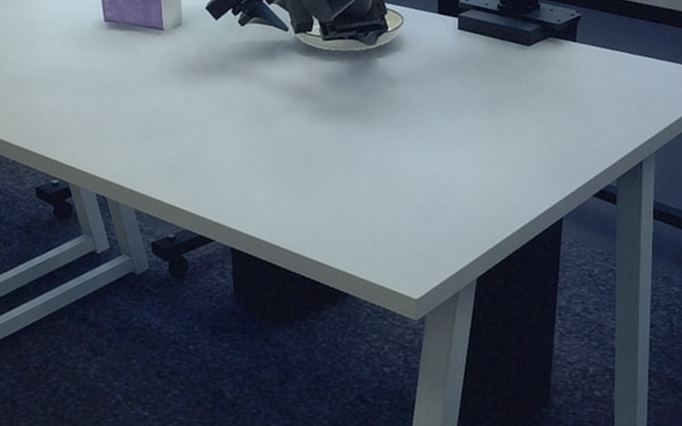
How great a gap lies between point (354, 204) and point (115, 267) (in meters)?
1.436

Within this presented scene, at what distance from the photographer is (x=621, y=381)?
74.80 inches

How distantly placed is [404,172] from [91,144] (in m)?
0.417

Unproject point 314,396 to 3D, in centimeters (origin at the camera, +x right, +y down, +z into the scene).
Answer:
(-5.1, 35.9, 230.1)

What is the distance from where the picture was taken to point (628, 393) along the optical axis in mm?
1905

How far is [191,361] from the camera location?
241.5 centimetres

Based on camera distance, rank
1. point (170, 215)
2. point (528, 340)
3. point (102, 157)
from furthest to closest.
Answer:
point (528, 340)
point (102, 157)
point (170, 215)

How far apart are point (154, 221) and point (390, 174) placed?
5.431 feet

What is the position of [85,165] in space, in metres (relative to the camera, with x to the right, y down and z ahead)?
(-0.321, -0.060, 1.469)

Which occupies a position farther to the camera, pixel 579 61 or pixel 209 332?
pixel 209 332

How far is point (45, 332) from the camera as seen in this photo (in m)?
2.522

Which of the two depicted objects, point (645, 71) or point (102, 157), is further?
point (645, 71)

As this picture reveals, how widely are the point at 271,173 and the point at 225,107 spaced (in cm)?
23.6

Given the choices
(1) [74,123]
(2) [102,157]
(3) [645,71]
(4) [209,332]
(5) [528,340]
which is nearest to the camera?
(2) [102,157]

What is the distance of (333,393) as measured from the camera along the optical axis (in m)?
2.309

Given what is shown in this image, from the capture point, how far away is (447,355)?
4.467 ft

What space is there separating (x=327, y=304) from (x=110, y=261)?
1.694ft

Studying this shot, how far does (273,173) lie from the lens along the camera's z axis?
1.437 metres

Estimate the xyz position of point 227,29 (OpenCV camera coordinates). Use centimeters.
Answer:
(-19.1, -30.8, 196.2)

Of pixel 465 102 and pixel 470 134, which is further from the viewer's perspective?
pixel 465 102

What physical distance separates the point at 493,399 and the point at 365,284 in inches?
41.20

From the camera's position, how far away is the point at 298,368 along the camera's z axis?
2388mm

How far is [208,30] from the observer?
1.959 metres
